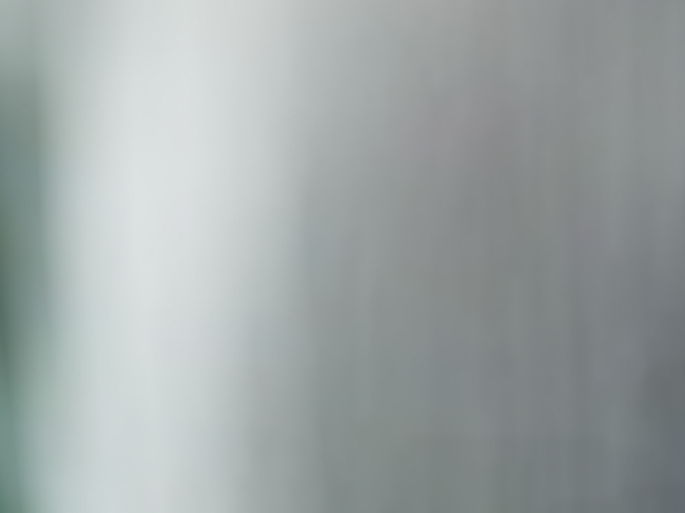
From where the picture was taken, the spot at 253,225 is about 1.8 inches away.
The spot at 401,309 lies at roughly 1.8 inches from the camera.
The distance between the lens and the spot at 429,86 is 1.8 inches.
The estimated distance from the spot at 492,37 to the spot at 167,144 is 0.6 inches.
The distance from the spot at 200,396 to the spot at 253,225 is 0.3 inches.
